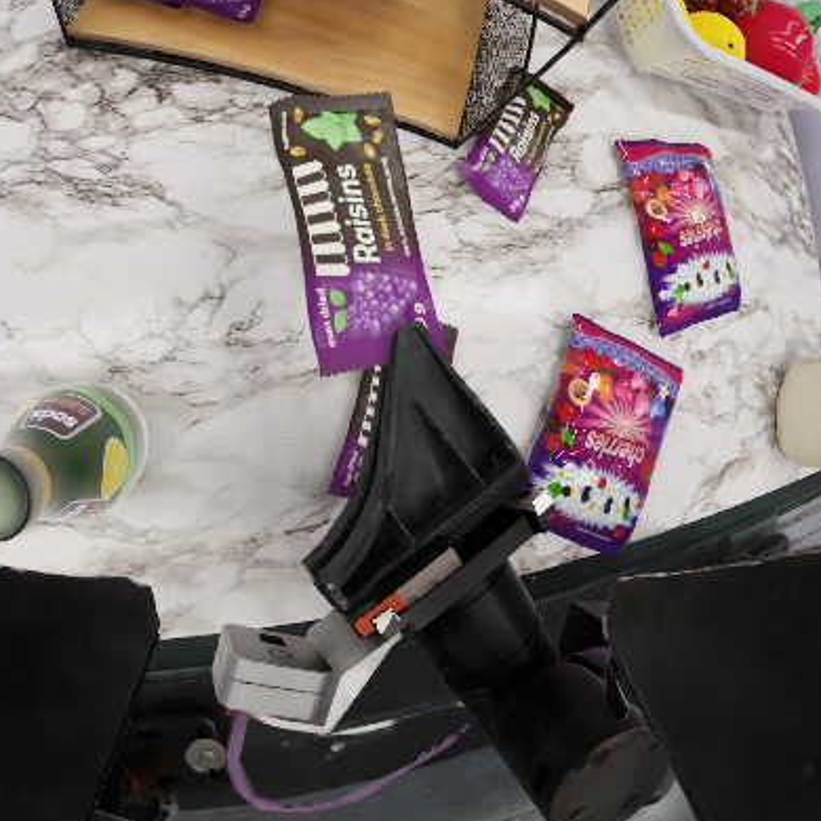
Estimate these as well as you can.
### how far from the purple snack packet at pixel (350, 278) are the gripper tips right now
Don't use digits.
one hundred seventy-two millimetres

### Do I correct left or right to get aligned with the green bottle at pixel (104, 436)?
left

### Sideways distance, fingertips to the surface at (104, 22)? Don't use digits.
left: one hundred seventy-three millimetres

